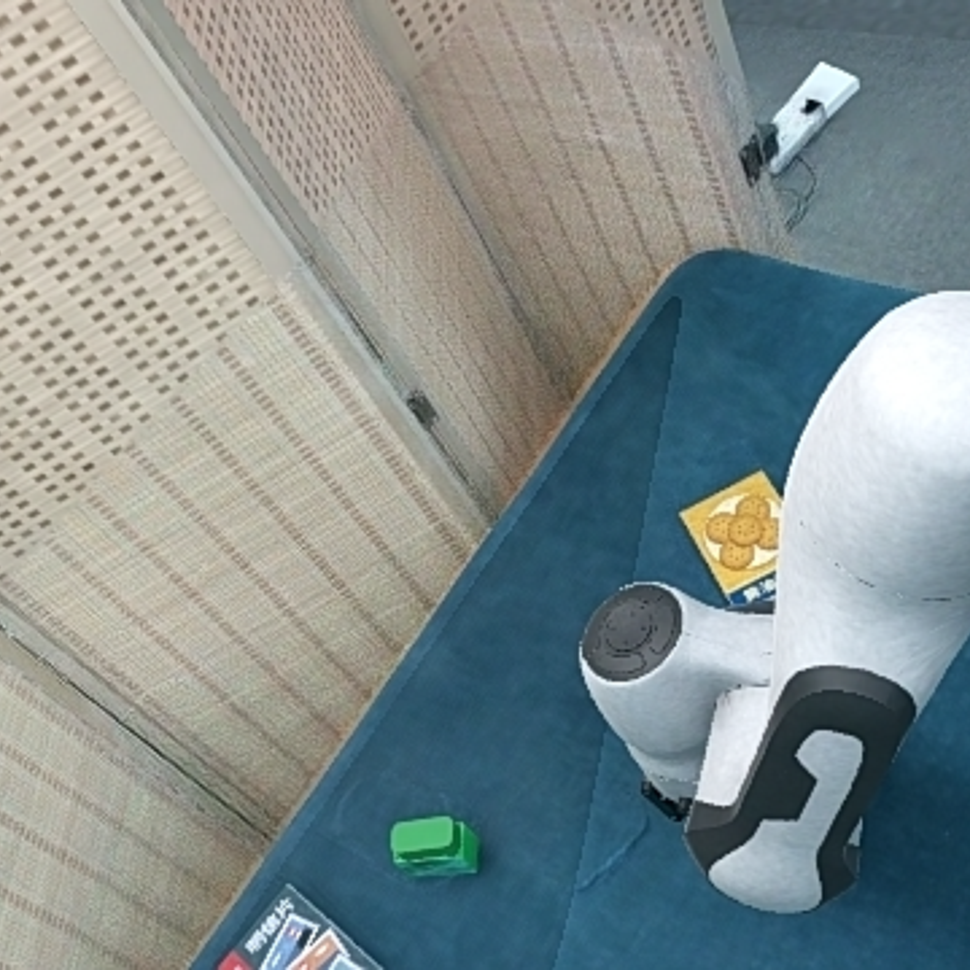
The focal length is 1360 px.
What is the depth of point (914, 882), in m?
1.022
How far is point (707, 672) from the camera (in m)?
0.816
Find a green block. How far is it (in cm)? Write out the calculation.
Location: (416, 855)
Edge pixels: (393, 849), (479, 843)
Size in the image = √((479 − 393)² + (849 − 843)²) = 86 px
Real size ≈ 7.7 cm
Distance = focal length × real size ÷ size in the image = 1360 × 7.7 ÷ 86 = 121.8 cm
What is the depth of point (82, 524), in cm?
133.2
